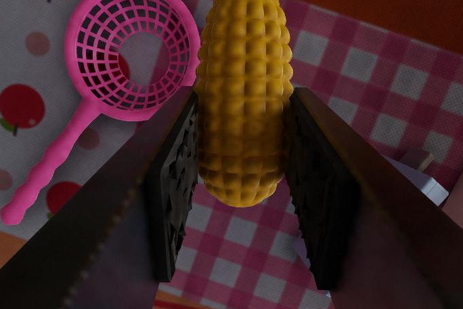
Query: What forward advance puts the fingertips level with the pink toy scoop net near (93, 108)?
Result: about 2.4 inches
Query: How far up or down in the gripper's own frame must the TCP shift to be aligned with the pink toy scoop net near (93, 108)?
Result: down: 0.6 inches
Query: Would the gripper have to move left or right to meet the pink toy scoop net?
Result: left
